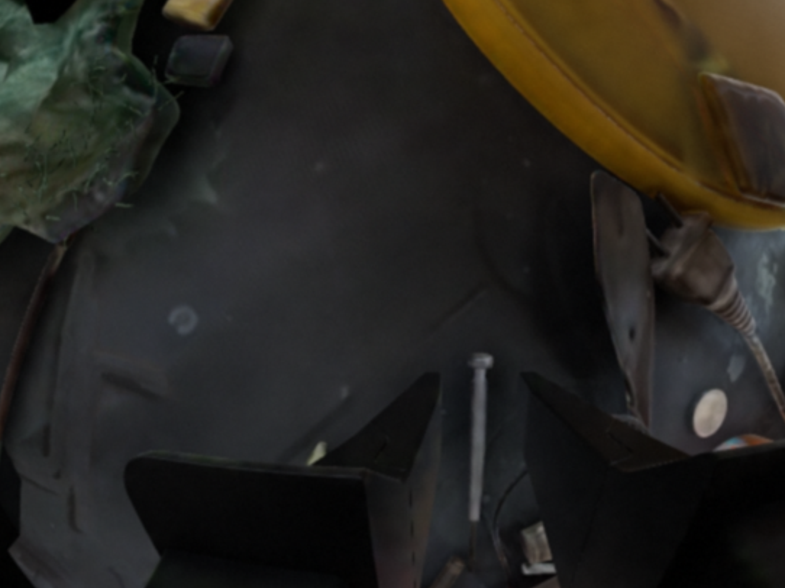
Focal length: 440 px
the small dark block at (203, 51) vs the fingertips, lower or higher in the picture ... higher
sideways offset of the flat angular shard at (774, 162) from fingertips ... 9.8 centimeters right
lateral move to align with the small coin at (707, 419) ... 9.0 centimeters right
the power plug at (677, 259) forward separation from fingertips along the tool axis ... 1.5 centimeters
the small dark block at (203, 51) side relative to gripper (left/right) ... left
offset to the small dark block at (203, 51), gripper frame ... 7.0 centimeters left, 9.1 centimeters up, 0.6 centimeters forward
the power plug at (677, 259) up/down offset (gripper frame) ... 3.3 centimeters up
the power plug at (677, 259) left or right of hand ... right
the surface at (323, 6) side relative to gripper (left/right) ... left
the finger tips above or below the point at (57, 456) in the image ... above
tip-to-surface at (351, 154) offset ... 3.3 centimeters left, 5.9 centimeters up, 1.6 centimeters forward
